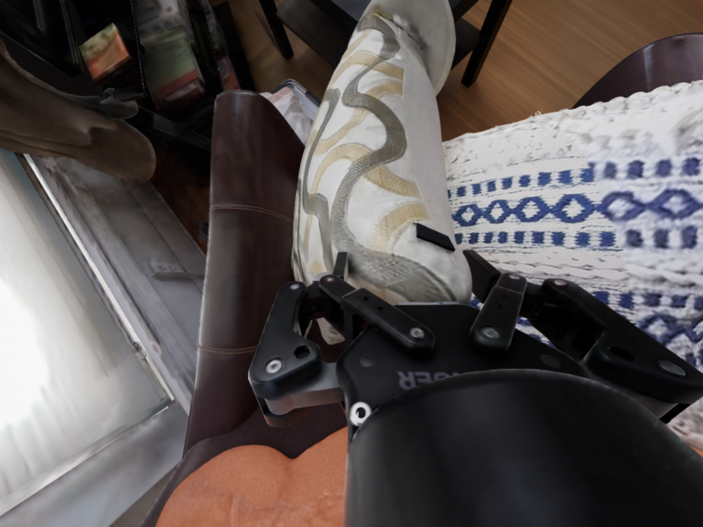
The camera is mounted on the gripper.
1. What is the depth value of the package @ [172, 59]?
The depth of the package @ [172, 59] is 80.4 centimetres.
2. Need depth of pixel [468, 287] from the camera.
The depth at pixel [468, 287] is 11.0 centimetres.
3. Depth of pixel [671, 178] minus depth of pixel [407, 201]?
Taking pixel [407, 201] as the reference, pixel [671, 178] is farther away by 8.8 centimetres.
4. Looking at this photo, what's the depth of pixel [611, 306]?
Pixel [611, 306] has a depth from the camera of 25.2 centimetres.
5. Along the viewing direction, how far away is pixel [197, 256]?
As far as I can tell, pixel [197, 256] is 109.8 centimetres from the camera.
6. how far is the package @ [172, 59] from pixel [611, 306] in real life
Straight-line distance, pixel [611, 306] to the package @ [172, 59]: 142.4 centimetres.
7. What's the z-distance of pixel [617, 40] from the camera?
Pixel [617, 40] appears at a camera distance of 94.4 centimetres.
